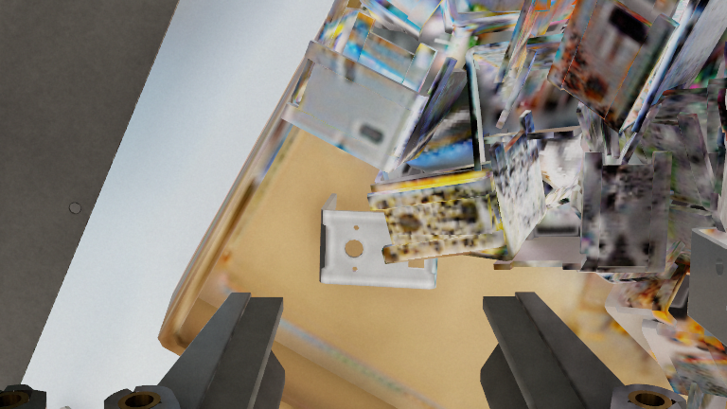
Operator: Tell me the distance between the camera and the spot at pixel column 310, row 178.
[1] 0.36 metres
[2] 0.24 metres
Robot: 2
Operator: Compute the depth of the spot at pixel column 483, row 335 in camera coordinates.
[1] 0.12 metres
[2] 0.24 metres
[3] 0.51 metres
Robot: 2
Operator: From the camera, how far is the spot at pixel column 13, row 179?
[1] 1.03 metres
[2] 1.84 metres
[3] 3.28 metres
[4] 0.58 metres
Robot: 4
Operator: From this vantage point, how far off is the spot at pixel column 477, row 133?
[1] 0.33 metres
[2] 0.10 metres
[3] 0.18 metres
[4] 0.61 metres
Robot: 3
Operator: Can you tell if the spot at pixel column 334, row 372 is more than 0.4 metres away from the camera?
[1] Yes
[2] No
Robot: 2
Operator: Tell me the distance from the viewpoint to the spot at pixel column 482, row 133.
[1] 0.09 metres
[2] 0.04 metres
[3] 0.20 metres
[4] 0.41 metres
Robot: 3
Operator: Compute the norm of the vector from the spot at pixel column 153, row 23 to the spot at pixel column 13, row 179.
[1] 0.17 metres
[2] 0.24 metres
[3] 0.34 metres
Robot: 1
